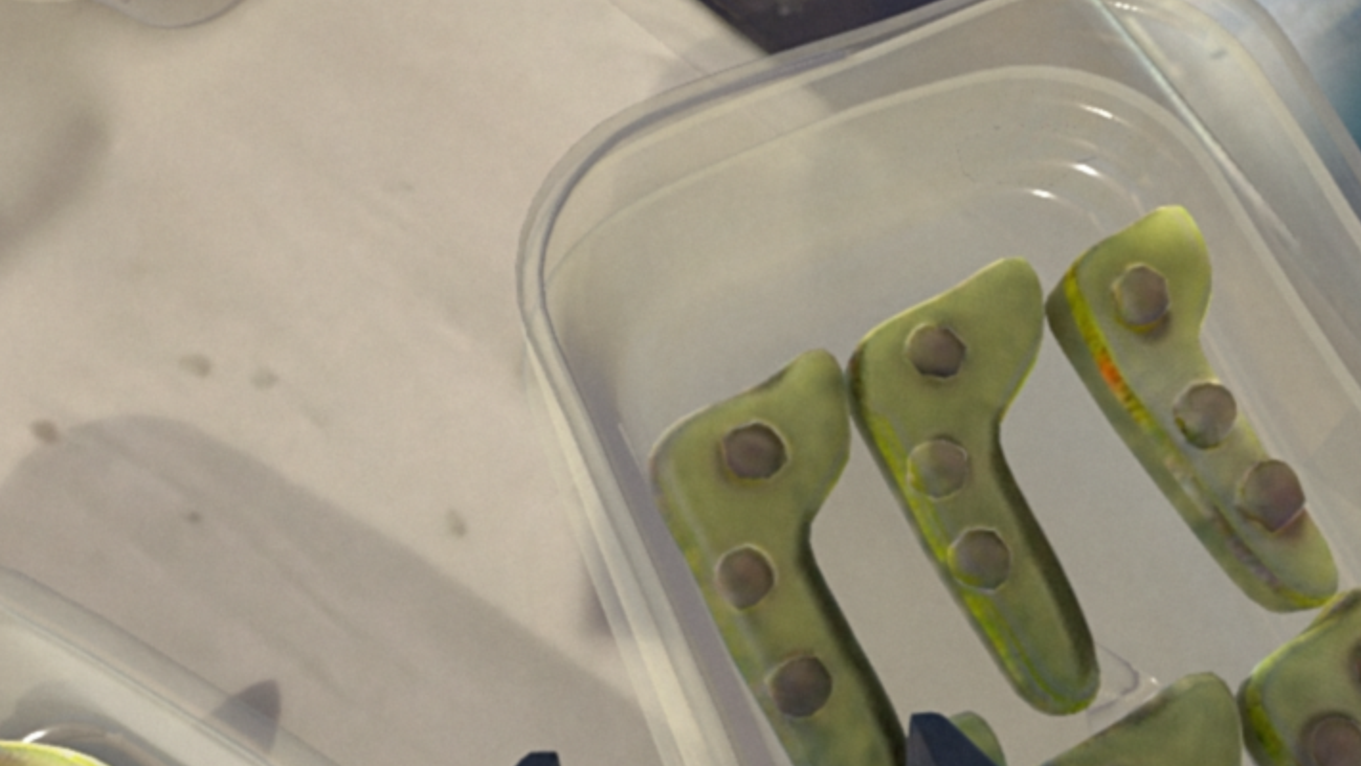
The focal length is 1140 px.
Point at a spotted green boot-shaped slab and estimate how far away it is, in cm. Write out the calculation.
Pixel: (940, 406)
Endpoints: (937, 295), (994, 662)
Apparent span = sqrt((994 - 937)**2 + (662 - 295)**2) = 371 px
Real span ~ 5.9 cm
Distance from the camera = focal length * real span / apparent span = 1140 * 5.9 / 371 = 18.1 cm
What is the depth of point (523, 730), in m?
0.21
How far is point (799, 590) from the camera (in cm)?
17.4
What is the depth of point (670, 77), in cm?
25.5
